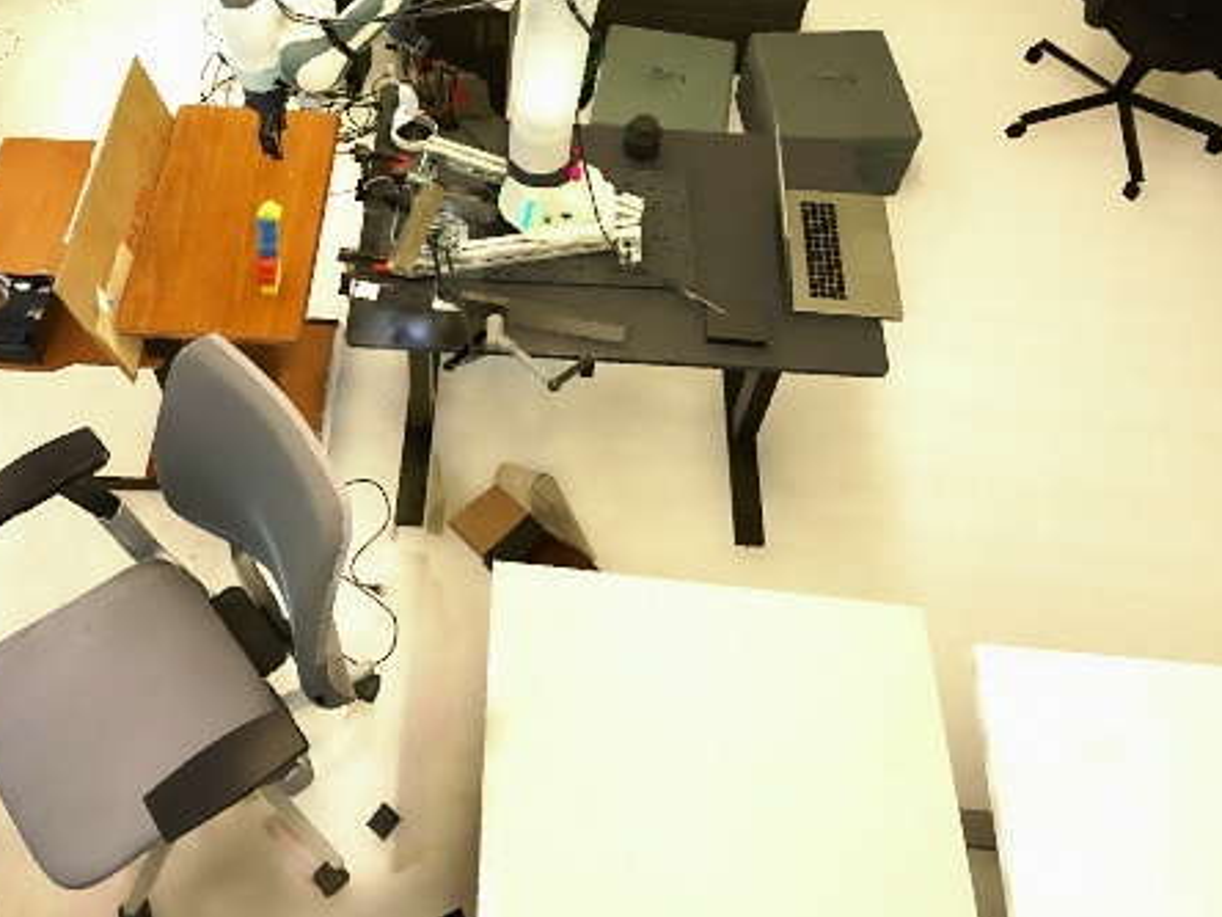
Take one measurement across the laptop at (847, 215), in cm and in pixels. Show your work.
Actual size ~ 21.4 cm
Edges: (781, 222), (885, 212)
Size in the image = sqrt((885 - 781)**2 + (222 - 212)**2) = 104 px
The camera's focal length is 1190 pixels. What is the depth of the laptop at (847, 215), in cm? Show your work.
Depth = focal length * actual size / size in the image = 1190 * 21.4 / 104 = 244.9 cm
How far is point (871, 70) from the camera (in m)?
3.38
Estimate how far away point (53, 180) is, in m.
2.60
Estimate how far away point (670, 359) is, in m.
2.17
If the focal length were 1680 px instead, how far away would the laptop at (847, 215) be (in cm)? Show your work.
Depth = focal length * actual size / size in the image = 1680 * 21.4 / 104 = 345.7 cm
